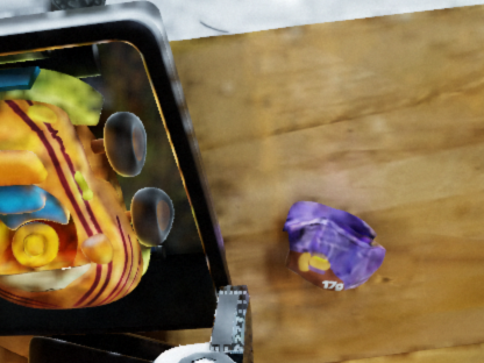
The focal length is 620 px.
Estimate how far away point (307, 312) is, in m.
0.40
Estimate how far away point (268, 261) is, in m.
0.37
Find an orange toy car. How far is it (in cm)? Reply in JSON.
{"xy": [2, 139], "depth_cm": 24.0}
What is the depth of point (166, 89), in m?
0.23
